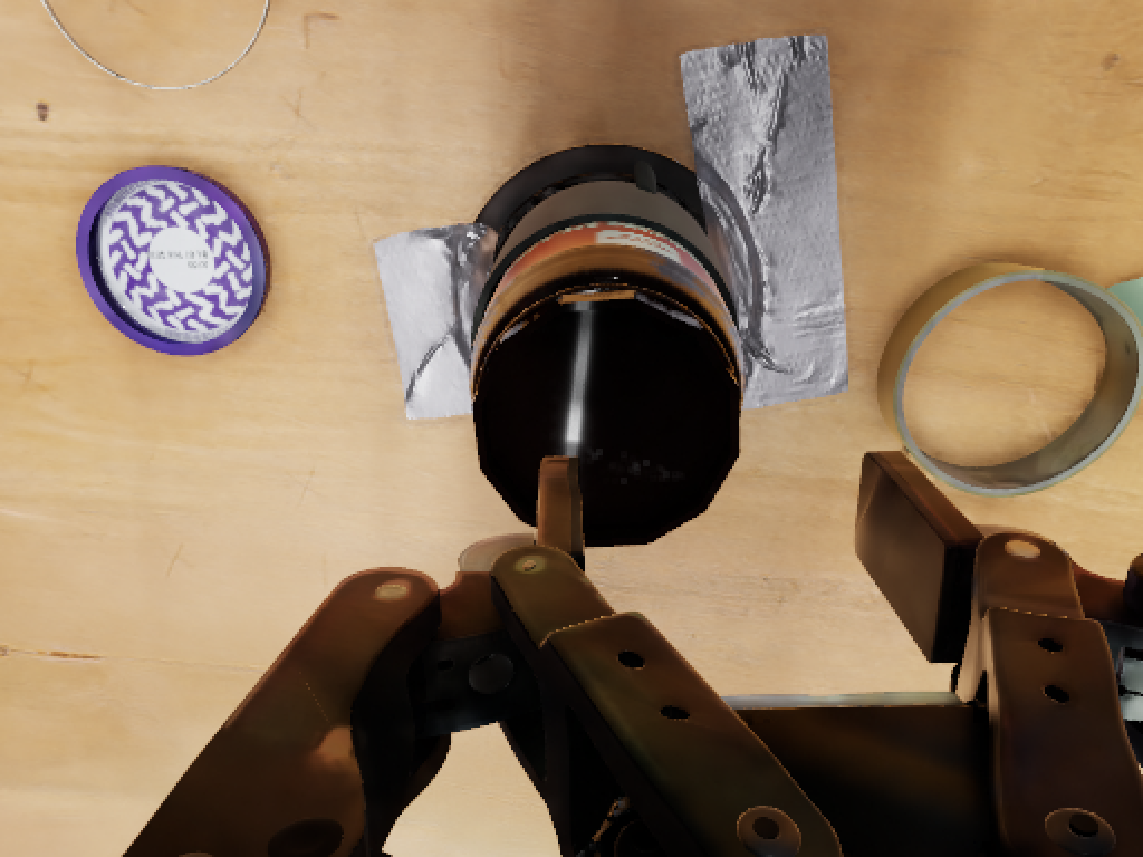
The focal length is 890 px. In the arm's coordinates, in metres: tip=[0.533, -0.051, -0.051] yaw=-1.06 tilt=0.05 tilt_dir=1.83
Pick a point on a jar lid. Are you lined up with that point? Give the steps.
Jar lid: at (193, 239)
Going straight down, the gripper lands at: (696, 427)
Gap right in the image ≈ -0.169 m
Gap up in the image ≈ 0.025 m
Image right, in the arm's axes = (cos(yaw), sin(yaw)) = (cos(-1.06), sin(-1.06)) = (0.489, -0.872)
Image up, in the arm's axes = (-sin(yaw), cos(yaw)) = (0.872, 0.489)
Move = gap right · image right + gap up · image up = -0.169 · (0.489, -0.872) + 0.025 · (0.872, 0.489) = (-0.061, 0.160) m
Goal = tip + move = (0.533, -0.051) + (-0.061, 0.160) = (0.472, 0.109) m
Distance to move = √((-0.061)² + 0.160²) = 0.171 m
Lined up (within 0.02 m)? 0.171 ≥ 0.02, so no
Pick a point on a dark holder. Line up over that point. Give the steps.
Dark holder: at (612, 193)
Going straight down, the gripper lands at: (696, 427)
Gap right in the image ≈ -0.019 m
Gap up in the image ≈ 0.043 m
Image right, in the arm's axes = (cos(yaw), sin(yaw)) = (cos(-1.06), sin(-1.06)) = (0.489, -0.872)
Image up, in the arm's axes = (-sin(yaw), cos(yaw)) = (0.872, 0.489)
Move = gap right · image right + gap up · image up = -0.019 · (0.489, -0.872) + 0.043 · (0.872, 0.489) = (0.028, 0.038) m
Goal = tip + move = (0.533, -0.051) + (0.028, 0.038) = (0.561, -0.013) m
Distance to move = √(0.028² + 0.038²) = 0.047 m
Already lined up (within 0.02 m)? 0.047 ≥ 0.02, so no
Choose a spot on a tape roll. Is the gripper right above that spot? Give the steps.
Tape roll: at (1101, 420)
Going straight down, the gripper lands at: (696, 427)
Gap right in the image ≈ 0.156 m
Gap up in the image ≈ -0.040 m
Image right, in the arm's axes = (cos(yaw), sin(yaw)) = (cos(-1.06), sin(-1.06)) = (0.489, -0.872)
Image up, in the arm's axes = (-sin(yaw), cos(yaw)) = (0.872, 0.489)
Move = gap right · image right + gap up · image up = 0.156 · (0.489, -0.872) + (-0.040) · (0.872, 0.489) = (0.041, -0.156) m
Goal = tip + move = (0.533, -0.051) + (0.041, -0.156) = (0.574, -0.207) m
Distance to move = √(0.041² + (-0.156)²) = 0.161 m
Lined up (within 0.02 m)? 0.161 ≥ 0.02, so no
